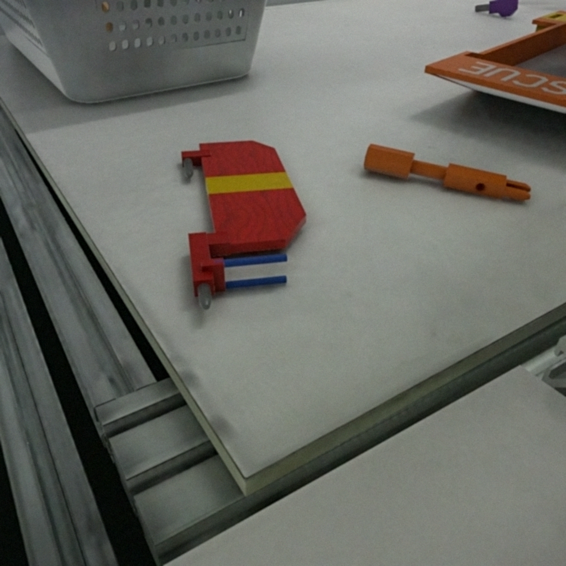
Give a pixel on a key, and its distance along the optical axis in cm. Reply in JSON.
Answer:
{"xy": [502, 8], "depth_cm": 81.4}

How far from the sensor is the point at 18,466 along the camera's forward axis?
24.2 cm

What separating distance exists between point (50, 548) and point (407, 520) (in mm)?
140

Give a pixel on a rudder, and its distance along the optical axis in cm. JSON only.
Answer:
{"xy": [264, 209], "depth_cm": 32.2}

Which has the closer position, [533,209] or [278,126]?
[533,209]

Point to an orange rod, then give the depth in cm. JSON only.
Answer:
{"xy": [485, 181], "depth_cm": 35.5}

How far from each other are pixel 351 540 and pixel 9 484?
27.2cm

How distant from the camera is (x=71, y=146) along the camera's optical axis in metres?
0.415

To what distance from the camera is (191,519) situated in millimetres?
195

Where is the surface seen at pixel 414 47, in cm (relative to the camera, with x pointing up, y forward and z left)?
(29.4, 67.0, -16.3)

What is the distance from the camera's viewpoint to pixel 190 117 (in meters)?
0.467

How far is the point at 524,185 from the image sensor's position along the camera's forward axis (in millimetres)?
360

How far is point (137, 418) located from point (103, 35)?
34.9 centimetres

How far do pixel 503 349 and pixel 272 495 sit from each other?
0.131 meters

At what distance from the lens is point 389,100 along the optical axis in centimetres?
51.1

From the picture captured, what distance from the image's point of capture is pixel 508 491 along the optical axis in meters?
0.186

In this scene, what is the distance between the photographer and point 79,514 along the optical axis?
225 millimetres

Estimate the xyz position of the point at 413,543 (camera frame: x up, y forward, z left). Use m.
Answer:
(-0.083, 0.171, -0.041)

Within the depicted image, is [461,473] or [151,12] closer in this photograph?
[461,473]

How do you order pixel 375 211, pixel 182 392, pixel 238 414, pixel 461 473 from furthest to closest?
pixel 375 211
pixel 182 392
pixel 238 414
pixel 461 473
